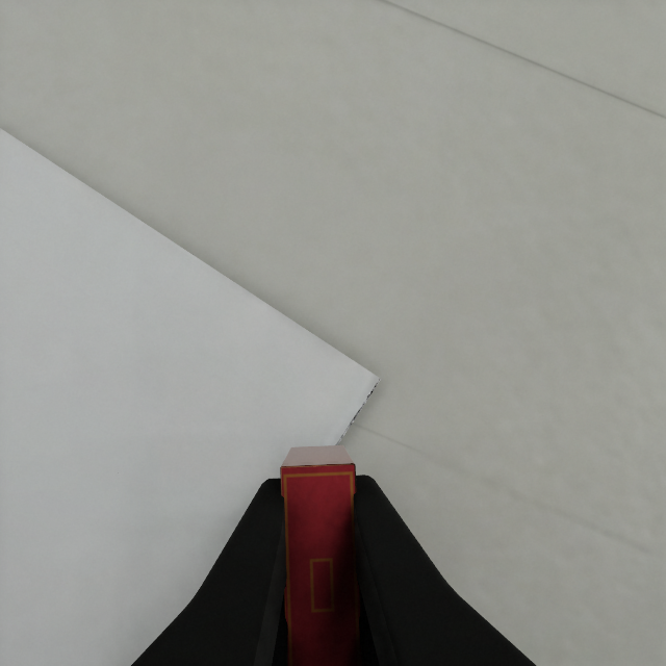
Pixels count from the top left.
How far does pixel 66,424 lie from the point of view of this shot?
Depth: 16.0 cm.

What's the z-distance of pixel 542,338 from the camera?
16.4 cm, roughly.

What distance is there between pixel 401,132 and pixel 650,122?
5.7 cm or so.

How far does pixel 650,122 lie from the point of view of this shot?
Roughly 16.6 cm from the viewpoint.

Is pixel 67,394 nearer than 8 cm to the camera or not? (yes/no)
no

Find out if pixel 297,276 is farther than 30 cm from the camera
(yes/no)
no

